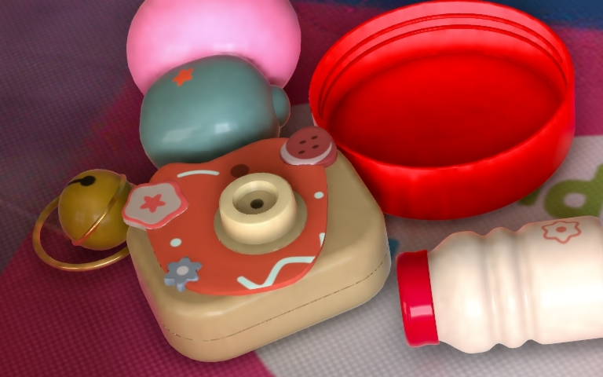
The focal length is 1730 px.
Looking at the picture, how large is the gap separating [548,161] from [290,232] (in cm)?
6.8

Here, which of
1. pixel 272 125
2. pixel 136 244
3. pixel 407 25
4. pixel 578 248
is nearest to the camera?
pixel 578 248

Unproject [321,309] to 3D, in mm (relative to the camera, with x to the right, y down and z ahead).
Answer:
(4, 27, 388)

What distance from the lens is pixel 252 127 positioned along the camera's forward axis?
41.3 centimetres

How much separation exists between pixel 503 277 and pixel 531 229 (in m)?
0.014

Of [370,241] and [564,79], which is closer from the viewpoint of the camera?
[370,241]

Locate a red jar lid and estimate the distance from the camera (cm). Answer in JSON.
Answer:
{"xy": [476, 67], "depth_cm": 44.8}

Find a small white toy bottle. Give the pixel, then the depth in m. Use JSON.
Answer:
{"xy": [470, 288], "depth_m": 0.362}

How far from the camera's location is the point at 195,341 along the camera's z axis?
0.383 meters

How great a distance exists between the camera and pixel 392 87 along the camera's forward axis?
0.447 m

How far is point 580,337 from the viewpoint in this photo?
36.8cm

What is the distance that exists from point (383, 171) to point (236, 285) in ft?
0.161

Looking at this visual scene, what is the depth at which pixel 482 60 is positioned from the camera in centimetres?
45.0

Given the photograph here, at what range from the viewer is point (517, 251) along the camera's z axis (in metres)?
0.365

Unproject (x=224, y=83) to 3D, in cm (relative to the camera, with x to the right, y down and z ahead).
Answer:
(-1.8, -2.5, 41.4)

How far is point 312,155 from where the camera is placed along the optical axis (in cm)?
40.2

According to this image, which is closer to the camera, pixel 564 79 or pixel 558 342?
pixel 558 342

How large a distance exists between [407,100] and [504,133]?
1.13 inches

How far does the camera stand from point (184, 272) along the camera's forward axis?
0.382 metres
